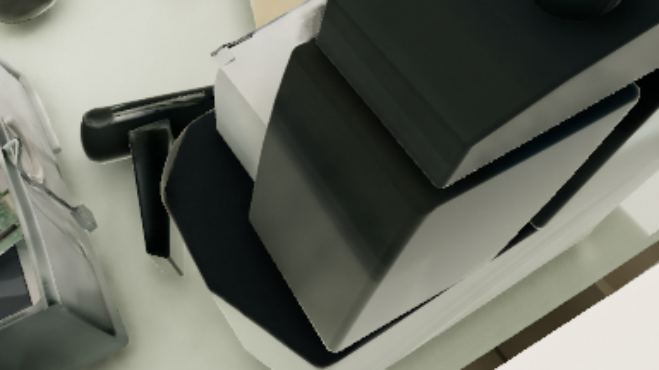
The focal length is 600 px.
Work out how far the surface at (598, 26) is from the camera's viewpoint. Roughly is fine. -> 13 cm
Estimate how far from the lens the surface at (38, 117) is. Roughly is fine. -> 44 cm
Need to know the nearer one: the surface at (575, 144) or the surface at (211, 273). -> The surface at (575, 144)
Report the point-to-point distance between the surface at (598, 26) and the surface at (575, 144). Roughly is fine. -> 4 cm
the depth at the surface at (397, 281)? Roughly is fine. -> 18 cm
